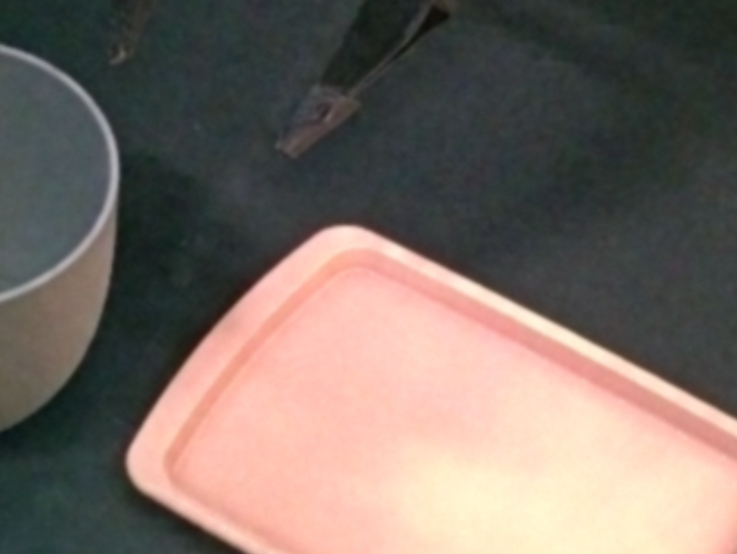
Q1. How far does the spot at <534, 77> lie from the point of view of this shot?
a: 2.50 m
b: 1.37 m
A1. b

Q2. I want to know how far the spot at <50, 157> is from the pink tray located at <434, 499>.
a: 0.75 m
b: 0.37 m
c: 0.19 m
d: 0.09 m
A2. c

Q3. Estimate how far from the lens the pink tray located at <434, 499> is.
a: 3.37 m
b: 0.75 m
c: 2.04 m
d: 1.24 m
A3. d

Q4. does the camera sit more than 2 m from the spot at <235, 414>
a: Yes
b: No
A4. b

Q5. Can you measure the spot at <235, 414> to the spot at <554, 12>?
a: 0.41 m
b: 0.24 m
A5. b

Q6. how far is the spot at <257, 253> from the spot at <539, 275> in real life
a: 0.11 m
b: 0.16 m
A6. a

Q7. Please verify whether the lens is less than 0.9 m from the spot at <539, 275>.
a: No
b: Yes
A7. a

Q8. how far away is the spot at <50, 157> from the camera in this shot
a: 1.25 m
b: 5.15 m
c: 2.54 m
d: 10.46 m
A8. a

